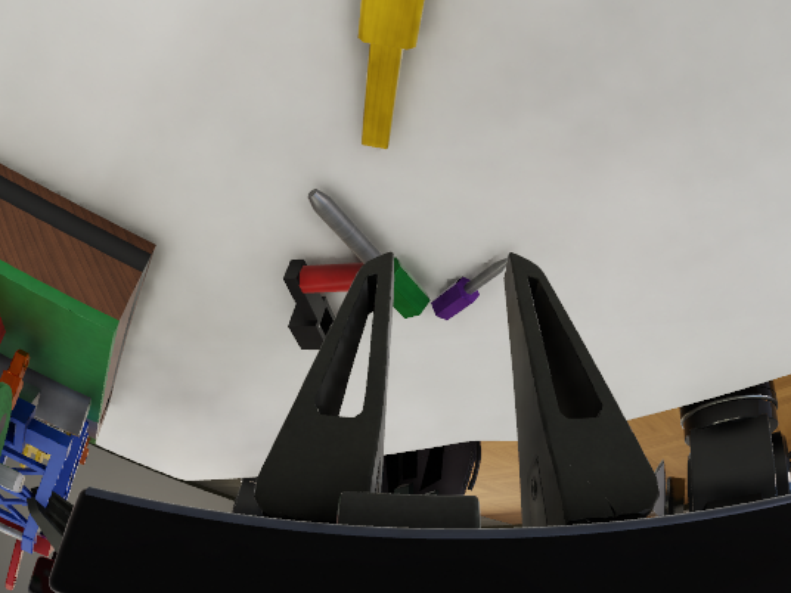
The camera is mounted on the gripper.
<question>Follow the gripper's pointing line: does it get within 3 centimetres of the yellow stepped peg?</question>
<answer>Nope</answer>
<question>Camera view: pixel column 539, row 120 left or right of the gripper?</question>
<answer>Right</answer>
<question>what's the side-to-side gap from the fingers to pixel column 47, row 390
A rough figure will do.</question>
<answer>26 centimetres to the left</answer>
<question>Pixel column 402, row 427, left of the hand or right of it?</question>
<answer>Left</answer>
<question>What's the along-axis gap between the gripper tips and the yellow stepped peg? A rough figure will do.</question>
<answer>3 centimetres</answer>
<question>Compute the distance along the gripper's forward axis from the finger tips to pixel column 539, row 120. A rough figure will do.</question>
<answer>5 centimetres</answer>
